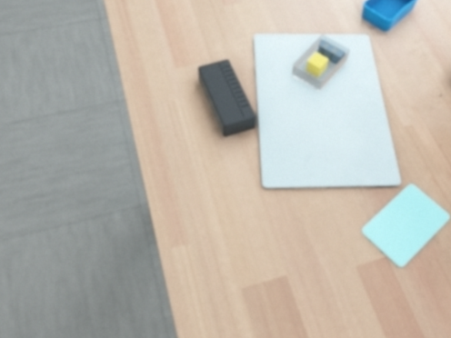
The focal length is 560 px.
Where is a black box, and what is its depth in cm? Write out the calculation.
Location: (226, 110)
Edges: (209, 104), (243, 90)
Span in the image = sqrt((243 - 209)^2 + (104 - 90)^2) = 37 px
Actual span ≈ 5.7 cm
Depth = focal length * actual span / span in the image = 560 * 5.7 / 37 = 86.3 cm
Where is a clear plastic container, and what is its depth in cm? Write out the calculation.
Location: (298, 64)
Edges: (306, 49), (335, 75)
Span in the image = sqrt((335 - 306)^2 + (75 - 49)^2) = 39 px
Actual span ≈ 6.2 cm
Depth = focal length * actual span / span in the image = 560 * 6.2 / 39 = 89.0 cm
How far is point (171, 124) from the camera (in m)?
0.83
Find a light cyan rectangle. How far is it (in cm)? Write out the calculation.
Location: (391, 227)
Edges: (386, 205), (425, 242)
Span in the image = sqrt((425 - 386)^2 + (242 - 205)^2) = 54 px
Actual span ≈ 7.0 cm
Depth = focal length * actual span / span in the image = 560 * 7.0 / 54 = 72.6 cm
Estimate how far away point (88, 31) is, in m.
1.95
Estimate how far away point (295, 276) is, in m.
0.70
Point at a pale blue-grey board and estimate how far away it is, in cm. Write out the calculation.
Location: (345, 152)
Edges: (258, 113), (383, 106)
Span in the image = sqrt((383 - 258)^2 + (113 - 106)^2) = 125 px
Actual span ≈ 19.5 cm
Depth = focal length * actual span / span in the image = 560 * 19.5 / 125 = 87.4 cm
